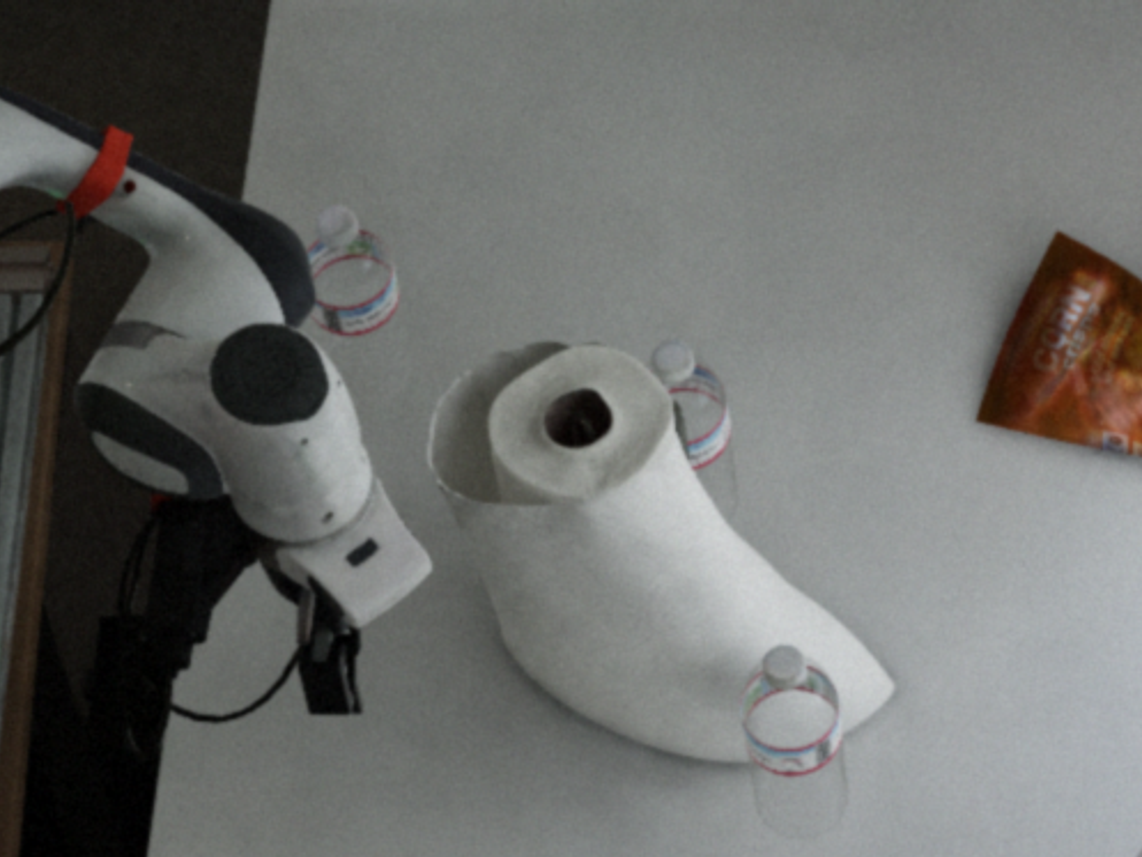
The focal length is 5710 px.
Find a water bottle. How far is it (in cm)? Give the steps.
Position in the image: (809, 759)
Endpoints: (749, 753), (842, 744)
Size in pixels = sqrt((842 - 749)^2 + (753 - 744)^2) = 93 px
True size ≈ 6.2 cm
Depth = focal length * true size / size in pixels = 5710 * 6.2 / 93 = 380.7 cm
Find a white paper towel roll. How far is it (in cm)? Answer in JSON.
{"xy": [628, 649], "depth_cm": 376.3}
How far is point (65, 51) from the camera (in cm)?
517.8
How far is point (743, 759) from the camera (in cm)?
385.2
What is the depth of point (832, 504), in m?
3.961
